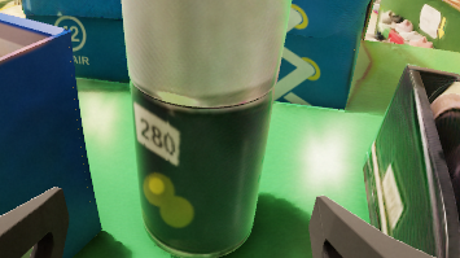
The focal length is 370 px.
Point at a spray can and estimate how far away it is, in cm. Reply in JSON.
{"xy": [211, 180], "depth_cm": 15.3}
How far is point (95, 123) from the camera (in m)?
0.288
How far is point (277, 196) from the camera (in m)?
0.226
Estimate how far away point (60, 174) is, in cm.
15.3
